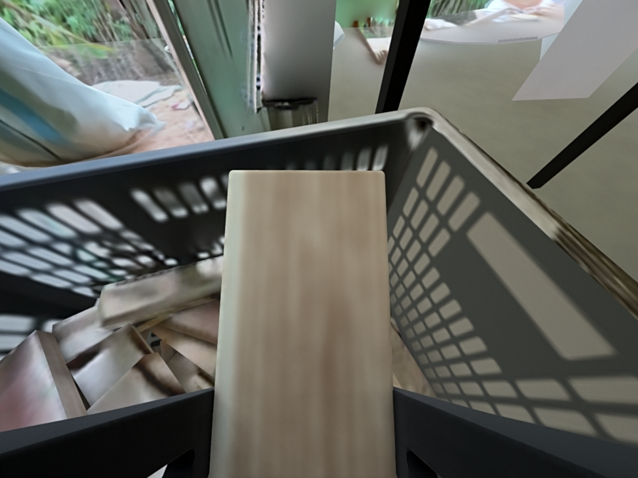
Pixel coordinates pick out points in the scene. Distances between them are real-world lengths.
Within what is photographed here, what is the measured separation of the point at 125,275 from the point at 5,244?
3.53 inches

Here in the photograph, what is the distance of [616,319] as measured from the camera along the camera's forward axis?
11.0cm

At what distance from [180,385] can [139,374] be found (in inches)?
1.25

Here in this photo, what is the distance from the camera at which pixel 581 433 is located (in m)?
0.14

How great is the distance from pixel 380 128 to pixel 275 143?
0.317 ft

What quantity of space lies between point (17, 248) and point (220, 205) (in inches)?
6.78

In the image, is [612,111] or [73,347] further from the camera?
[612,111]

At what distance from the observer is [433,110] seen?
0.20 metres

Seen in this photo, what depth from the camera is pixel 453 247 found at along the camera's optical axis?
0.651 ft

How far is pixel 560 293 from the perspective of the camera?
0.424 feet

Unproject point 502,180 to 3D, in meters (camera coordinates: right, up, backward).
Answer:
(0.138, 0.044, -0.153)

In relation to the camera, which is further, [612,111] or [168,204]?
[612,111]

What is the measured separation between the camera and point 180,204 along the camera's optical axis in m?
0.19

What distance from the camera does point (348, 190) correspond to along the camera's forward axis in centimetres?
6.1

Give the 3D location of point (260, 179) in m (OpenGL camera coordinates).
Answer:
(-0.018, 0.018, -0.062)

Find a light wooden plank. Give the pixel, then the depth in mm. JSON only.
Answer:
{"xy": [281, 327], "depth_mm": 56}

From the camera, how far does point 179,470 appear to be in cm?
4.5

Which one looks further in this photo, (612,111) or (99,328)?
(612,111)
